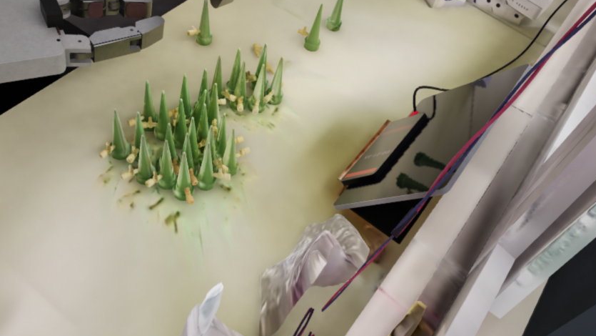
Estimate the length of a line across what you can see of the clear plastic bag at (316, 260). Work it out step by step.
Real size: about 15.2 cm
Edge pixels: (261, 301), (357, 231)
Apparent size = sqrt((357 - 261)^2 + (301 - 231)^2) = 119 px
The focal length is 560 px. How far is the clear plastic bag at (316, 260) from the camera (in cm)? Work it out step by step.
Depth = focal length * real size / apparent size = 560 * 15.2 / 119 = 71.5 cm
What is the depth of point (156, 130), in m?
0.862
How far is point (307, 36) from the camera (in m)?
1.054
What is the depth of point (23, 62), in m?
0.775
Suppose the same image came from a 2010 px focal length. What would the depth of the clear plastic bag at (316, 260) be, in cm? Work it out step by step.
Depth = focal length * real size / apparent size = 2010 * 15.2 / 119 = 256.7 cm
